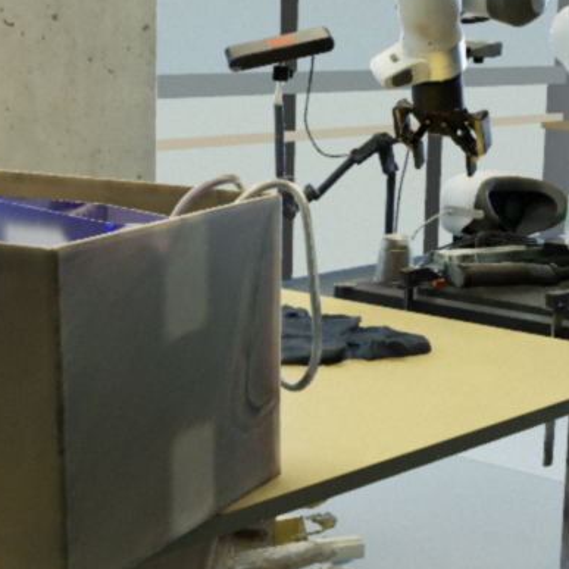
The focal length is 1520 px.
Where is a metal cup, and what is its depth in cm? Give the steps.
Position in the image: (396, 244)
Opposite edges: (391, 285), (399, 234)
Size in pixels = √((399 - 391)² + (285 - 234)²) = 52 px
Physical size ≈ 8.6 cm
Depth = focal length × physical size / size in pixels = 1520 × 8.6 / 52 = 251.4 cm
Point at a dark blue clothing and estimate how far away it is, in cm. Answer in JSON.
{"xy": [359, 346], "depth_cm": 187.7}
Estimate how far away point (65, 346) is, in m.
1.029
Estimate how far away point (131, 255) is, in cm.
109.9
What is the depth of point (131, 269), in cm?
110.1
